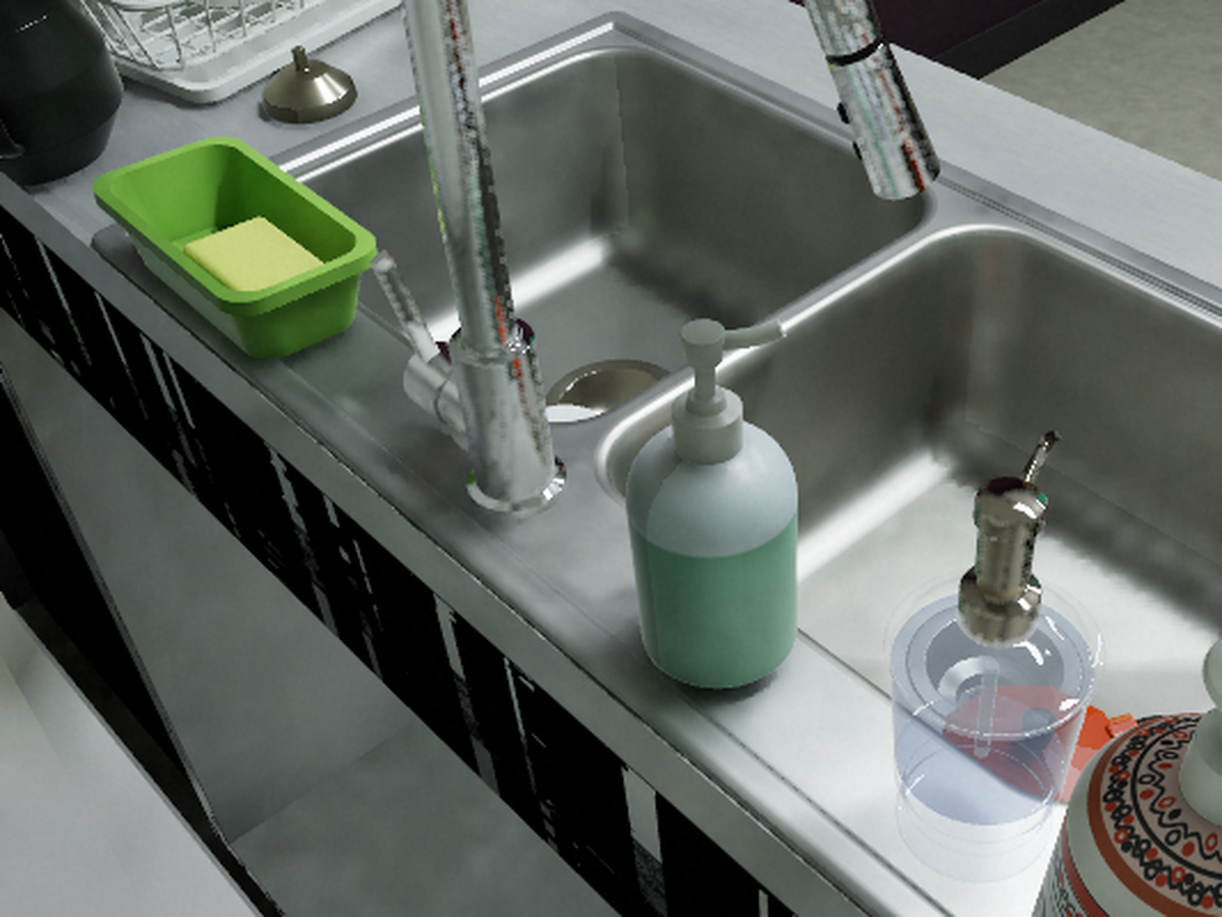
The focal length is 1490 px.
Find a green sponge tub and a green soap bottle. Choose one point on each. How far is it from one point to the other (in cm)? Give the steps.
Green sponge tub: at (326, 296), depth ~ 91.4 cm
Green soap bottle: at (737, 510), depth ~ 64.4 cm
Offset across the image ~ 28.2 cm
Depth offset = 91.4 - 64.4 = 27.0 cm
Total distance = sqrt(offset across the image**2 + depth offset**2) = sqrt(28.2**2 + 27.0**2) = 39.0 cm
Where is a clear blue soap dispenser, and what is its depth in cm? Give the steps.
Position in the image: (952, 661)
Opposite edges: (887, 666), (1104, 650)
Apparent span = sqrt((1104 - 887)**2 + (666 - 650)**2) = 218 px
Physical span ~ 8.4 cm
Depth = focal length * physical span / apparent span = 1490 * 8.4 / 218 = 57.4 cm
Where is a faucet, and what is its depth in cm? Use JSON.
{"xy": [507, 395], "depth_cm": 76.4}
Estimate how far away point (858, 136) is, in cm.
70.6
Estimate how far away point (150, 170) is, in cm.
98.6
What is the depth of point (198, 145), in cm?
100.5
